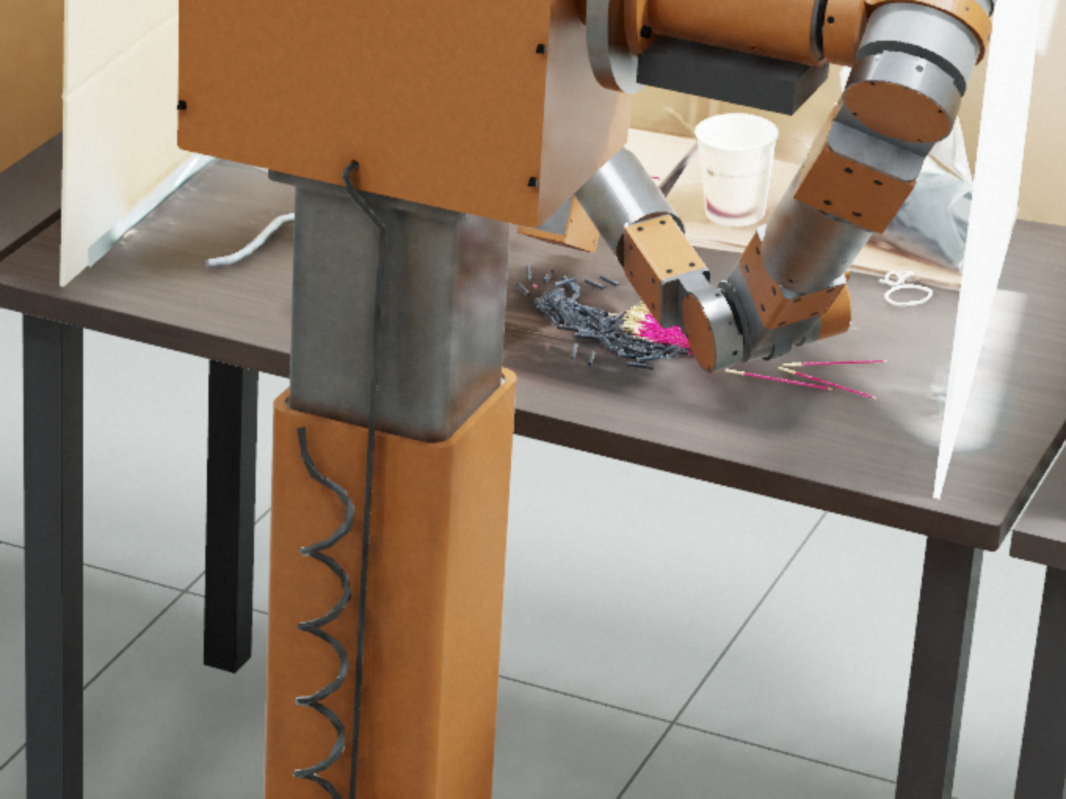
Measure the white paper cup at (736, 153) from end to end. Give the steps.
True size ≈ 10.6 cm
Edge pixels: (736, 112), (736, 225)
Size in pixels = 225 − 112 = 113 px
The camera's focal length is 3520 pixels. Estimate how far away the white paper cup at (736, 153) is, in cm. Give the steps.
Distance from the camera = focal length × true size ÷ size in pixels = 3520 × 10.6 ÷ 113 = 330.2 cm
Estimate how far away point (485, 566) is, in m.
2.595
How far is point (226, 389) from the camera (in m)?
3.734
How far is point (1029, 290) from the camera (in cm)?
316.5
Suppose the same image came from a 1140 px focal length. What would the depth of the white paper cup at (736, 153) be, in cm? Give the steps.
Distance from the camera = focal length × true size ÷ size in pixels = 1140 × 10.6 ÷ 113 = 106.9 cm
